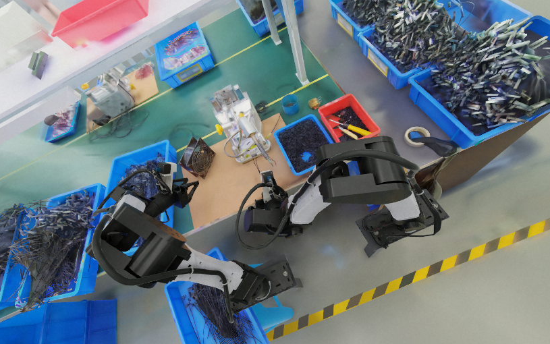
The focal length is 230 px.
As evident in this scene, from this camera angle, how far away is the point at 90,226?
2.746ft

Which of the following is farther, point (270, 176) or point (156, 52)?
point (156, 52)

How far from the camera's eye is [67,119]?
1313mm

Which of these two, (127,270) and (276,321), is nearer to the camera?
(127,270)

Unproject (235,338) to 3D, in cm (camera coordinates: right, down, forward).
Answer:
(-15.4, 64.4, 85.0)

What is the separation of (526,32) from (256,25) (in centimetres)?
102.2

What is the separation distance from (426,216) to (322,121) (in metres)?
0.455

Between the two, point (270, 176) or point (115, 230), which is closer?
point (115, 230)

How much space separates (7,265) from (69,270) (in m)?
0.326

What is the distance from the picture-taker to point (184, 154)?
82.1cm

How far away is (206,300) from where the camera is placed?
90.0 cm

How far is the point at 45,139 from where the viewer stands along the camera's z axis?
1268mm

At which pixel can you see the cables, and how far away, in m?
(56, 245), 0.795 m

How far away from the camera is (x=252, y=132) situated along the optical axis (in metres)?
0.717

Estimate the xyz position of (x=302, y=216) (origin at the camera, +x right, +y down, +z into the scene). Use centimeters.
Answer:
(5.7, 9.6, 48.0)

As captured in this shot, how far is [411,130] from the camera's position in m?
0.757

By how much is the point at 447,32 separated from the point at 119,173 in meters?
1.311

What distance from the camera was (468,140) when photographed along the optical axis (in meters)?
0.659
